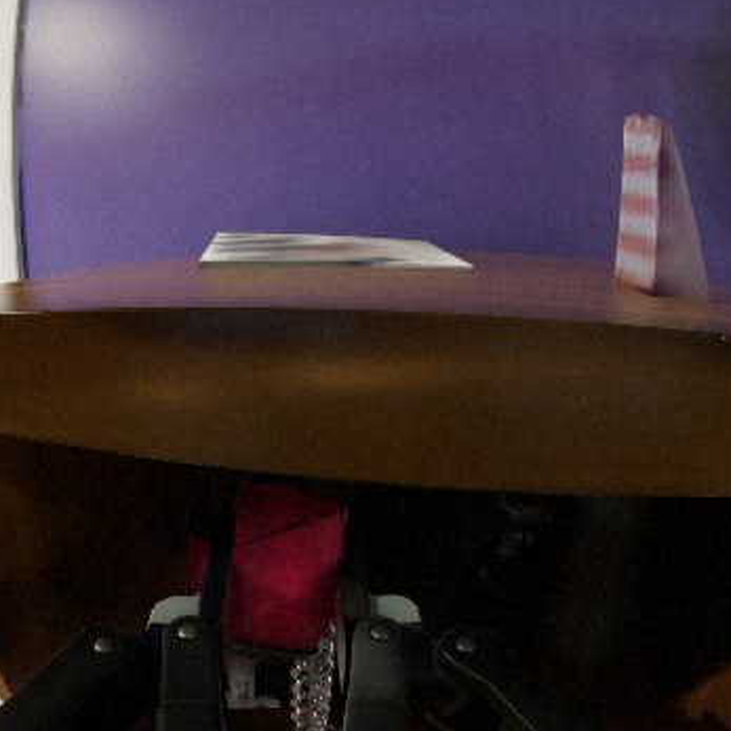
i need the depth for the small striped packet near (658, 173)
Give it in inches. Round it. Digits only.
Answer: 5
What distance is there between the small striped packet near (658, 173) and the pink strap near (298, 586)? Give it in inches. Round it. Digits only.
Answer: 6
How far is point (481, 456) away from point (361, 188)? Give it in inches. Round it. Digits only.
Answer: 17
How far does point (361, 188) lie from the point of view of this shot? Give it in inches. Round it. Digits only.
Answer: 19
Say which is nearer to the lens: the pink strap near (298, 586) or point (140, 517).
Answer: pink strap near (298, 586)
Kindly provide the distance between point (336, 704) and point (704, 68). Give it in inches. Round it. Digits only.
Answer: 28
Of point (481, 456) and point (336, 704), which is a longer way from the camera?
Answer: point (336, 704)
